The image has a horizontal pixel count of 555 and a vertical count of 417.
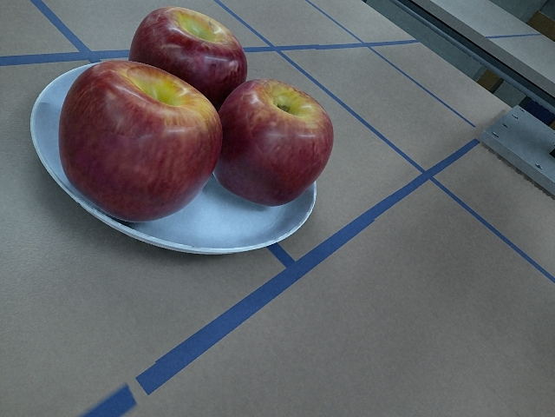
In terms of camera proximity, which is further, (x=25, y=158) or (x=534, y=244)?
(x=534, y=244)

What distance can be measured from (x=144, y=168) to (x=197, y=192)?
42mm

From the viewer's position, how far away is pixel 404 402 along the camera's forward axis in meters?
0.226

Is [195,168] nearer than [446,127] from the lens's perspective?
Yes

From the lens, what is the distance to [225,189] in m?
0.281

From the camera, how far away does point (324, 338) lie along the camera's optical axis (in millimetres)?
234

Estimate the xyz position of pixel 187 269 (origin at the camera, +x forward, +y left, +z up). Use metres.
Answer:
(0.228, 0.050, -0.034)

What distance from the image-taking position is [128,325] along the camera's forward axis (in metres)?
0.193

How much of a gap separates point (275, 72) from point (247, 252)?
27.0 cm

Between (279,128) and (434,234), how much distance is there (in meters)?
0.198

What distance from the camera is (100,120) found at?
7.07 inches

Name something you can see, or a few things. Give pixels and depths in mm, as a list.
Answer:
- red apple (284, 135): 233 mm

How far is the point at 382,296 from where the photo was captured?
27.8cm

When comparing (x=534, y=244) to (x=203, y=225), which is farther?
(x=534, y=244)

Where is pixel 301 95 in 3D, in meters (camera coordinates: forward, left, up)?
(0.268, -0.016, 0.074)

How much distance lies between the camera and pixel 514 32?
66.83 inches

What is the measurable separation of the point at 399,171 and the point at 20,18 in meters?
0.360

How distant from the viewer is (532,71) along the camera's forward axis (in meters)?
1.237
